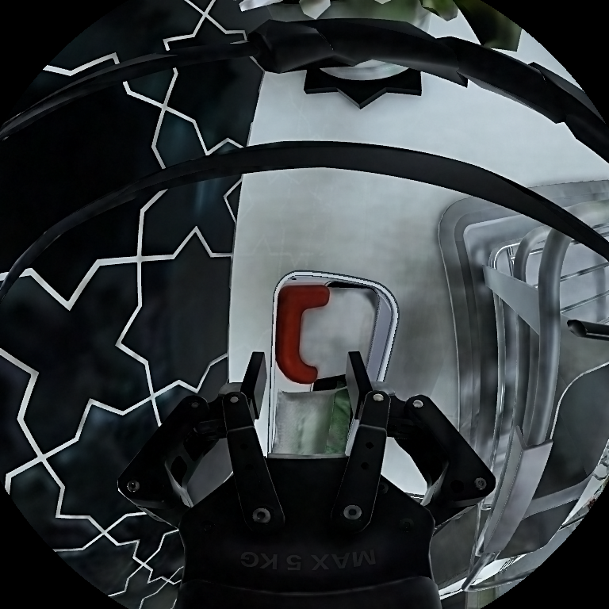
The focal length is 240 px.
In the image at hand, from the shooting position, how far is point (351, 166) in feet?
0.08

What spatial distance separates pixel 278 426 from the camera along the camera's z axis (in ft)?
0.57

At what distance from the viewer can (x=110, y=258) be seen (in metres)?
0.11

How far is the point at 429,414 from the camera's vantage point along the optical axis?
89 mm

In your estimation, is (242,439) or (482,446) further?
(482,446)

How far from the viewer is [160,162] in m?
0.12

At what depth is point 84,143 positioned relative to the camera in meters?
0.07

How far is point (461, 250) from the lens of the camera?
152mm

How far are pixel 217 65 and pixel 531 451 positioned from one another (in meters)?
0.31

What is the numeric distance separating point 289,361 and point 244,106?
0.770 feet

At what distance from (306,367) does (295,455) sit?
8.9cm

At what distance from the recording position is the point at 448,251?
155 mm

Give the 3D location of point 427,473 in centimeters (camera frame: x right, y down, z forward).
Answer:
(5.4, 7.4, 7.9)

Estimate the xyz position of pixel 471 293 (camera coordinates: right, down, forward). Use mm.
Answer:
(128, -9, 155)

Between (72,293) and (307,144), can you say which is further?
(72,293)

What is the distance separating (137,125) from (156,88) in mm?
32

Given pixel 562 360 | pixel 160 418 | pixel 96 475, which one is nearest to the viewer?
pixel 562 360
